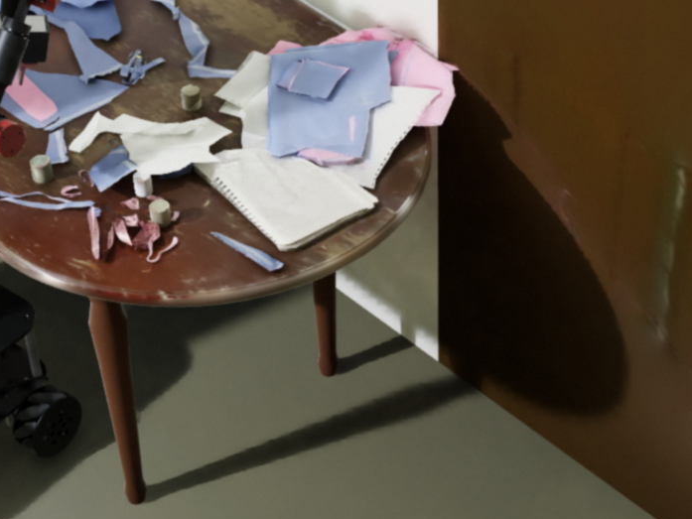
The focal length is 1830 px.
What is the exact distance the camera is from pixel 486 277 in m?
3.890

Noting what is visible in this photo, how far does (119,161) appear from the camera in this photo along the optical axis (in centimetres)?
347.5

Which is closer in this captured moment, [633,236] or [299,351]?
[633,236]

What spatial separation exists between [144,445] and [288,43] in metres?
0.966

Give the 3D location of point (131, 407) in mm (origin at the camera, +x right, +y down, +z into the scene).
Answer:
(-435, 300, 3727)

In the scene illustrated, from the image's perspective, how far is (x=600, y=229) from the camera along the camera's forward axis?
3.512 m

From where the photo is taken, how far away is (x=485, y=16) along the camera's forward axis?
3.466 metres

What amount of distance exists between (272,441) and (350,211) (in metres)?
0.866

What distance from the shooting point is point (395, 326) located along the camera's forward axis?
4.284 m

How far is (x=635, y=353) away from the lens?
3.615 meters

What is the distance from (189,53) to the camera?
3.770 m

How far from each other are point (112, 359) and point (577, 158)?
0.989 m

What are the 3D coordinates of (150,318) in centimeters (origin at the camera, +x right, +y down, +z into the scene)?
(-46.3, 13.9, 435.3)

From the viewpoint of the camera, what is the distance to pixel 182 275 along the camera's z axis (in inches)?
128.22

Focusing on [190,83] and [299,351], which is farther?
[299,351]

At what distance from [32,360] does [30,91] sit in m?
0.634

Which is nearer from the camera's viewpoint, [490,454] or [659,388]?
[659,388]
